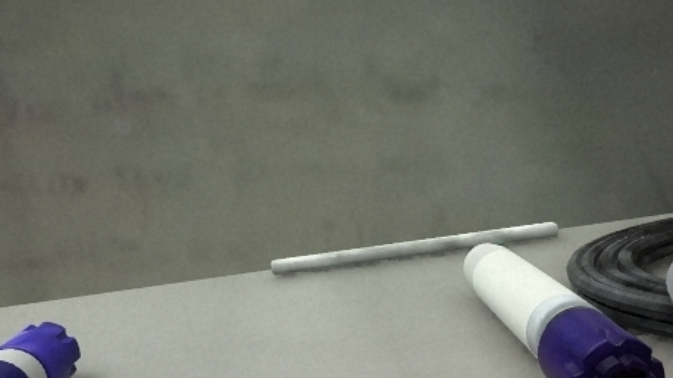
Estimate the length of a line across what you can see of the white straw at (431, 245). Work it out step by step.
True span ≈ 12.5 cm
Opposite edges: (272, 268), (558, 228)
Span in pixels = sqrt((558 - 272)^2 + (268 - 228)^2) = 289 px
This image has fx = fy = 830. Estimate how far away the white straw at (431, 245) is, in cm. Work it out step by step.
Depth = focal length * true span / span in pixels = 830 * 12.5 / 289 = 35.9 cm
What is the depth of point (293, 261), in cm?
35.3
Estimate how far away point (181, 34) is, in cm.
87.6
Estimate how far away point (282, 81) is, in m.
0.898
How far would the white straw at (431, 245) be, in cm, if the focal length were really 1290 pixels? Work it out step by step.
Depth = focal length * true span / span in pixels = 1290 * 12.5 / 289 = 55.8 cm
